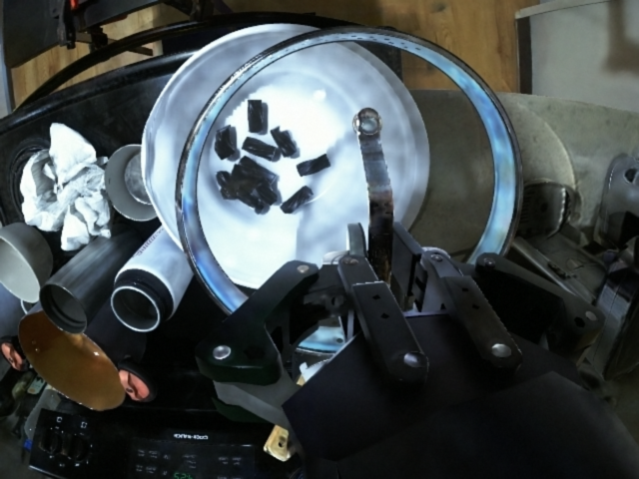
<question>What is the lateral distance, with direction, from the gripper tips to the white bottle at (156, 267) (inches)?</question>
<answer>left: 7.1 inches</answer>
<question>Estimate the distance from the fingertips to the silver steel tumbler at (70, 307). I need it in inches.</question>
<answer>16.6 inches</answer>
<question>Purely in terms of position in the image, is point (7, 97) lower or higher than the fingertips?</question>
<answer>higher</answer>
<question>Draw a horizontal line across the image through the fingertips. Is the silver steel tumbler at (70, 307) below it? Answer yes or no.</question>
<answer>yes</answer>
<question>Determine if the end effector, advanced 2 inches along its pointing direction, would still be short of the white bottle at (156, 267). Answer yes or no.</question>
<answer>yes</answer>
